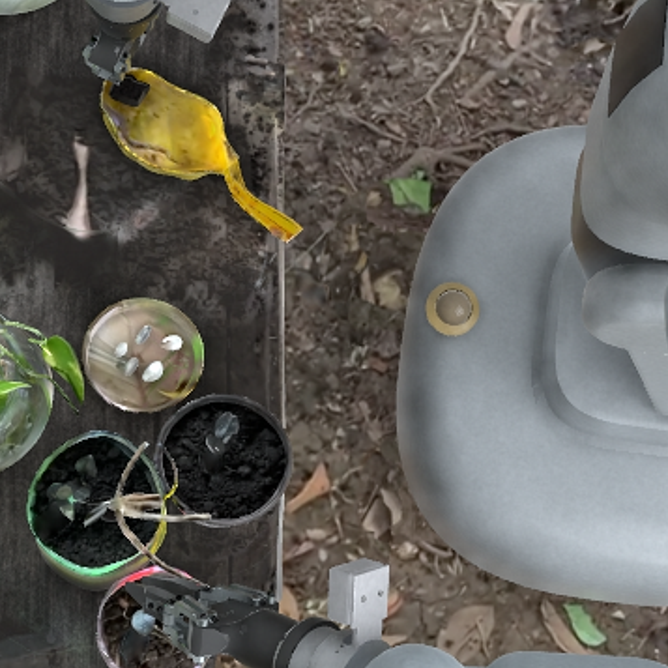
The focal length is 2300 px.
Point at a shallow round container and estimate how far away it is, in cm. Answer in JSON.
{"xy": [161, 322], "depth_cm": 219.7}
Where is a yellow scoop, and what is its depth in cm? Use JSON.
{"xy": [154, 128], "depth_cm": 223.6}
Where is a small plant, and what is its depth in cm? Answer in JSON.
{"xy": [64, 496], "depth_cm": 195.1}
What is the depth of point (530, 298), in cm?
268.7
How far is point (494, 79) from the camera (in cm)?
302.7
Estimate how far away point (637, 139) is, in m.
1.844
